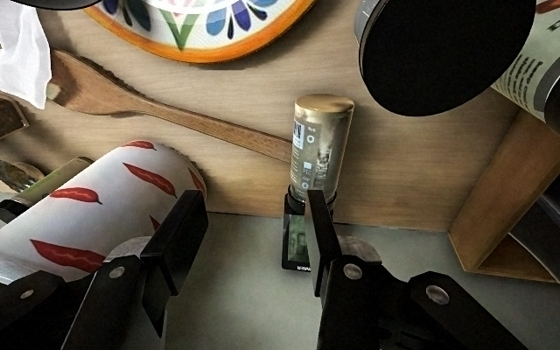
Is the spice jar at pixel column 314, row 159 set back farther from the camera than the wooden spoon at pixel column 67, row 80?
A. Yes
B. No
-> B
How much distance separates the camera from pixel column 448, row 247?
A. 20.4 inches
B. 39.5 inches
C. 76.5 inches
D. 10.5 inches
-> D
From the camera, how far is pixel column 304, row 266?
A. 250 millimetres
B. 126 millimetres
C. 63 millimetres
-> A
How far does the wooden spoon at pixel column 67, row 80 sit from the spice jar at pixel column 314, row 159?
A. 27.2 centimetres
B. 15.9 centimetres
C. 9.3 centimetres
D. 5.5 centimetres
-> A
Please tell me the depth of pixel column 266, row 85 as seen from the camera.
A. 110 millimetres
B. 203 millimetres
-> B
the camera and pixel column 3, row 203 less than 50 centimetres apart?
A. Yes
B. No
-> A
